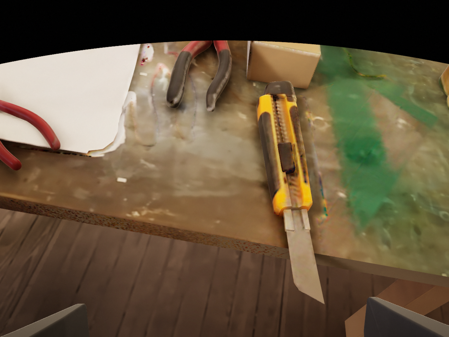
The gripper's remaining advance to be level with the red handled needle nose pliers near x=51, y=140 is 21.0 centimetres.
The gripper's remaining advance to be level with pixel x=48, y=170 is 19.9 centimetres.
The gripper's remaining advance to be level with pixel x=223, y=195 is 20.3 centimetres.
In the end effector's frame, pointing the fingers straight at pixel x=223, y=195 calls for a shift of 0.1 centimetres left and 2.8 centimetres down.
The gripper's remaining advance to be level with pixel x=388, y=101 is 33.2 centimetres.
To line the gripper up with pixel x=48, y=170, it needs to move 14.4 centimetres left.
